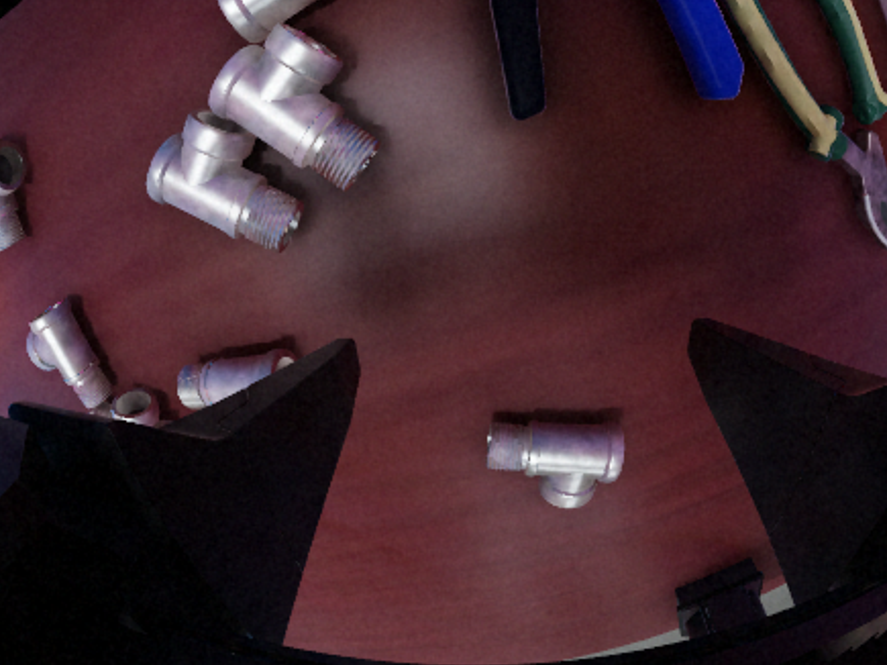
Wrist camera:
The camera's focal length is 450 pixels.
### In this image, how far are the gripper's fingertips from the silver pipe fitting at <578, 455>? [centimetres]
7.8 centimetres

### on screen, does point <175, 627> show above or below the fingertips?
below

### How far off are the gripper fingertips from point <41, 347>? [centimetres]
22.9 centimetres

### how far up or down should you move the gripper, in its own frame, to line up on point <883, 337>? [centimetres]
down by 3.4 centimetres

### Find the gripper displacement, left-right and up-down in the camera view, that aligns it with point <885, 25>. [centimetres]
right by 16.7 centimetres / up by 11.9 centimetres

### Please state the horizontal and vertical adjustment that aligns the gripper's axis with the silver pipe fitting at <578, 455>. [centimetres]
right by 2.7 centimetres / down by 6.6 centimetres

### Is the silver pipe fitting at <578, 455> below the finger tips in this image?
yes

